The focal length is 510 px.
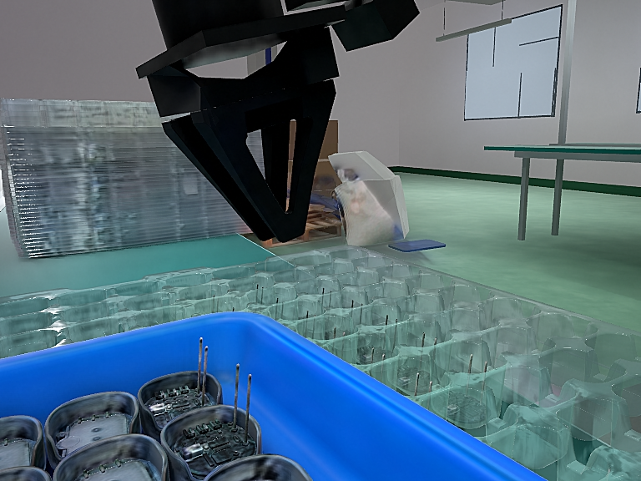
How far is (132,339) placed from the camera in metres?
0.184

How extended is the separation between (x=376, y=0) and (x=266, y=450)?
218 mm

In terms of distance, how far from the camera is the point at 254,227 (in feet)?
0.894

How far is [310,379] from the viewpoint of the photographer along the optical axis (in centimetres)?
15.7

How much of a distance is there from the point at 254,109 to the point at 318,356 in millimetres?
122

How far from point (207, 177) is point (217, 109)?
57 millimetres

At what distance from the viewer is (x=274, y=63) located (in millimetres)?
240

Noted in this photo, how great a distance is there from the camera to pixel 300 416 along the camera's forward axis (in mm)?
158

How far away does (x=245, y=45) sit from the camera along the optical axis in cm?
22.3

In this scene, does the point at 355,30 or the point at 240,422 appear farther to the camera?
the point at 355,30

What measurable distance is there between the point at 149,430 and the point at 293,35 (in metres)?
0.163

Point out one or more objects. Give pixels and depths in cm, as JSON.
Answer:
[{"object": "dark grey component", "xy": [234, 443], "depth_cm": 14.3}]

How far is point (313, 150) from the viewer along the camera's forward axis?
9.94 inches

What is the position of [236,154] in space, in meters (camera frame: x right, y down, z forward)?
(-0.037, -0.038, 0.227)

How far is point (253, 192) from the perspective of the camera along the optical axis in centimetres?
24.3

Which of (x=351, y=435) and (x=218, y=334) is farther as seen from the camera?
(x=218, y=334)

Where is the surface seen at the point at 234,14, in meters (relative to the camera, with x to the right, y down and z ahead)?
(-0.036, -0.094, 0.214)
